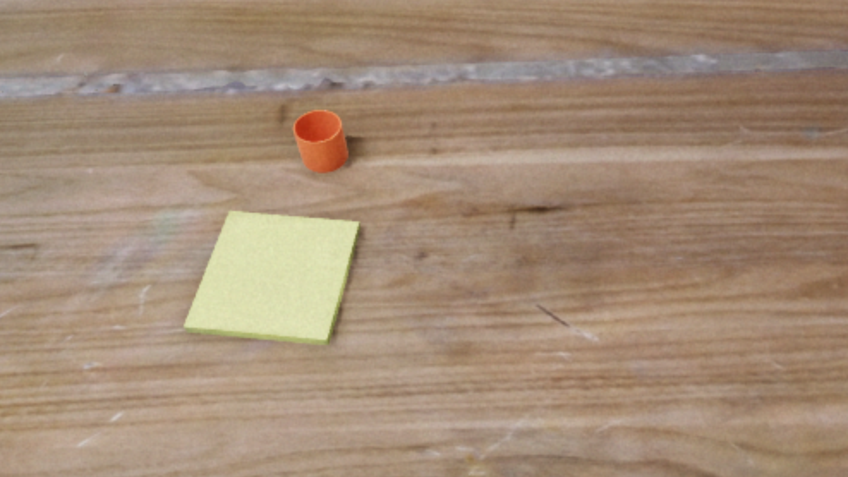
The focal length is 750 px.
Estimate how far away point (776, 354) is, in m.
0.376
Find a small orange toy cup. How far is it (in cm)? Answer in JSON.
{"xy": [328, 150], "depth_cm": 43.1}
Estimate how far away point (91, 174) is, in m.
0.447
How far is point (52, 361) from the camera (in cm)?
37.7
